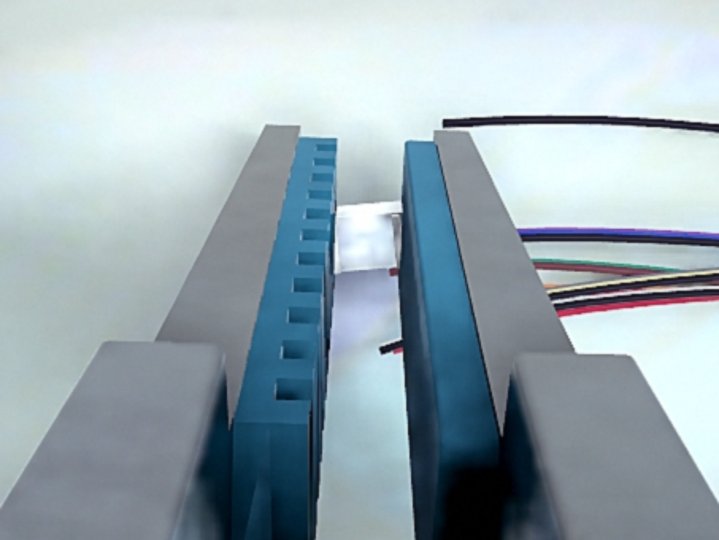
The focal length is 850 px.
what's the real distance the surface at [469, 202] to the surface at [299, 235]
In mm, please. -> 15
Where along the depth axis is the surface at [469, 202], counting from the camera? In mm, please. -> 69
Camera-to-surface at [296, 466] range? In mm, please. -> 45
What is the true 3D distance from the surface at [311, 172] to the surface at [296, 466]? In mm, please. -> 36
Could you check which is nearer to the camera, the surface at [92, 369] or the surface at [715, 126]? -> surface at [92, 369]
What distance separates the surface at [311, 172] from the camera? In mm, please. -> 76
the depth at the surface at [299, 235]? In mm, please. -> 64
